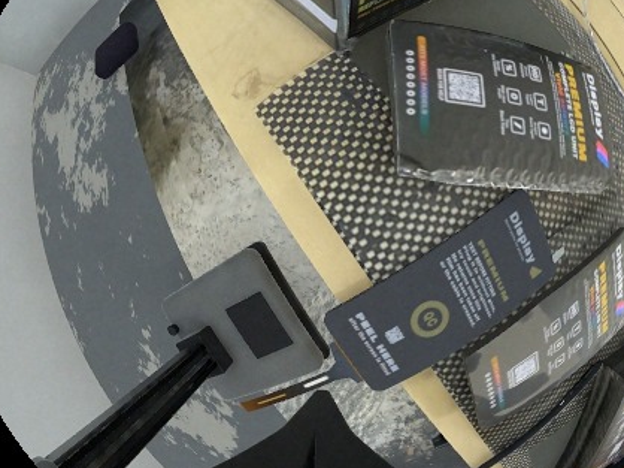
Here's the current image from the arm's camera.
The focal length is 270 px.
The picture puts the dark grey packet at column 554, row 316 at a depth of 13.0 cm.
Between the dark purple rounded block at column 126, row 47 and the dark grey phone screen at column 324, row 379, the nearer to the camera turns out to be the dark grey phone screen.
Relative to the camera, the spot at column 444, row 147 sits at a depth of 11.9 cm.
The picture puts the spot at column 591, row 272 at a depth of 12.1 cm.
The spot at column 442, row 150 has a depth from the camera of 11.9 cm.
The range from the camera to the spot at column 260, row 338 is 81.7 cm.
